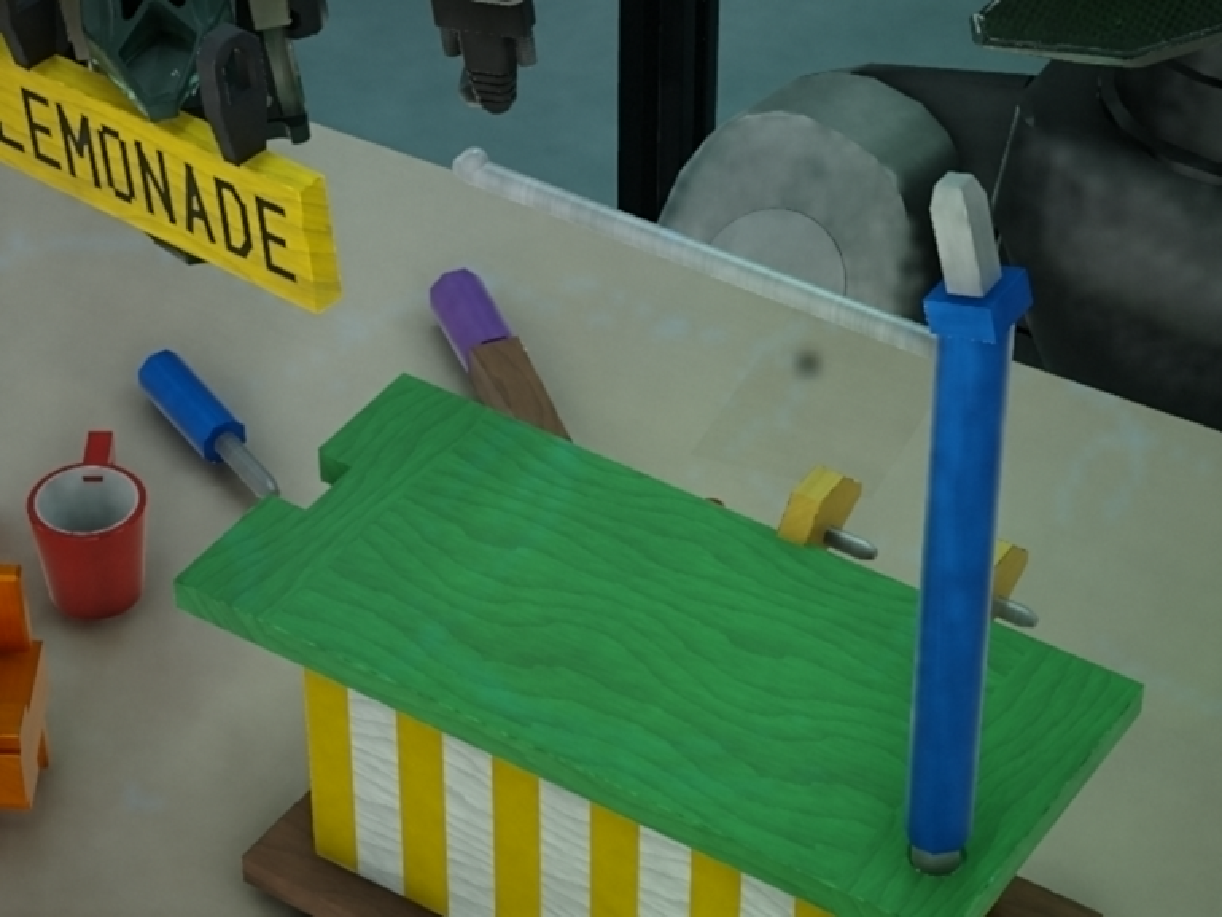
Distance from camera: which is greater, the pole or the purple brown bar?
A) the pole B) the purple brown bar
B) the purple brown bar

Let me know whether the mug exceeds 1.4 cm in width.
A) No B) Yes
B) Yes

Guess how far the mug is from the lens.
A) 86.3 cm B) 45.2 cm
A) 86.3 cm

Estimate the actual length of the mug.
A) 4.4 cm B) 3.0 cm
A) 4.4 cm

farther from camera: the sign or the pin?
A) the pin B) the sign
A) the pin

